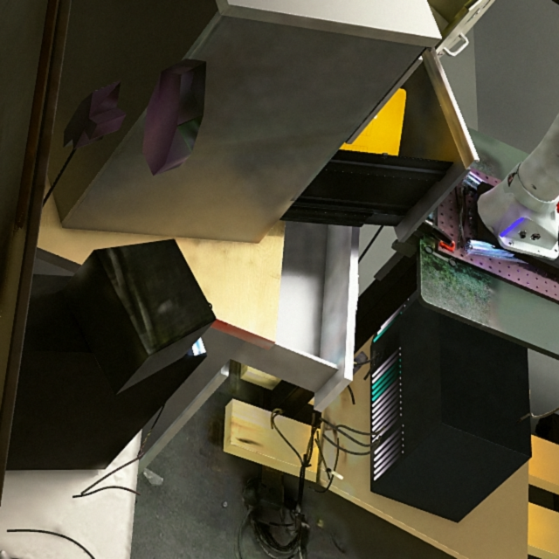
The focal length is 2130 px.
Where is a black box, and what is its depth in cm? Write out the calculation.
Location: (166, 302)
Edge pixels: (108, 248), (169, 364)
Span in the image = √((169 − 108)² + (364 − 248)²) = 131 px
Physical span ≈ 23.0 cm
Distance from the camera = focal length × physical span / span in the image = 2130 × 23.0 / 131 = 374.0 cm
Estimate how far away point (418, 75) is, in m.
4.565
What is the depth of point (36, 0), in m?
2.810
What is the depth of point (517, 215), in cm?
473.4
